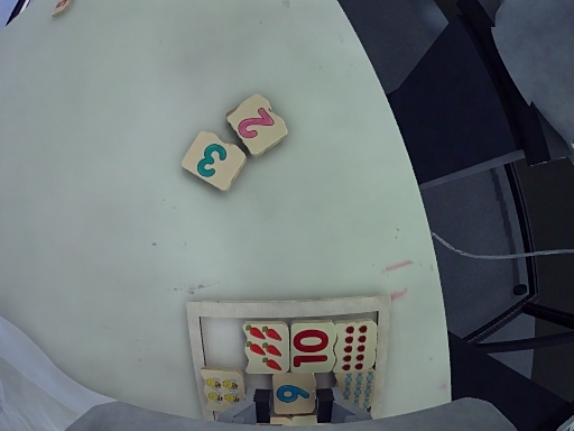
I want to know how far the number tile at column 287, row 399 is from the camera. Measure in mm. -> 148 mm
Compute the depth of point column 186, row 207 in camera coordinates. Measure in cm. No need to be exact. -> 16 cm
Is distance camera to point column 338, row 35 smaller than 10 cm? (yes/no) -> no
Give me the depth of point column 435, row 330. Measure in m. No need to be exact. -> 0.16 m
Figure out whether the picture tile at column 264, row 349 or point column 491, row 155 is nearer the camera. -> the picture tile at column 264, row 349
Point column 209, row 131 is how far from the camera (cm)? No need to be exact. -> 17 cm
